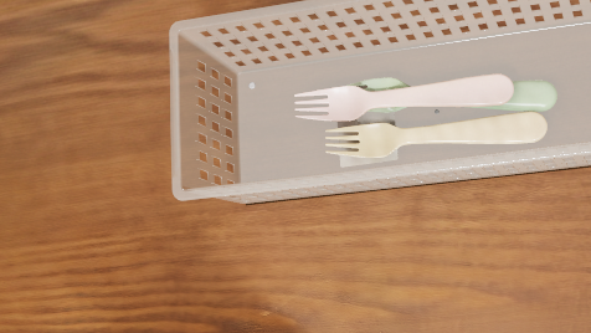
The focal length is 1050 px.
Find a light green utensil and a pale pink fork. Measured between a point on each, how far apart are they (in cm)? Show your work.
Light green utensil: at (529, 97), depth ≈ 73.7 cm
Pale pink fork: at (347, 96), depth ≈ 76.9 cm
Gap across the image ≈ 13.0 cm
Depth gap = 76.9 - 73.7 = 3.2 cm
Distance = √(gap across the image² + depth gap²) = √(13.0² + 3.2²) = 13.4 cm
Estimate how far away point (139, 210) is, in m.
0.816
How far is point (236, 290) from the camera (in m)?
0.783
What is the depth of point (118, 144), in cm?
83.1
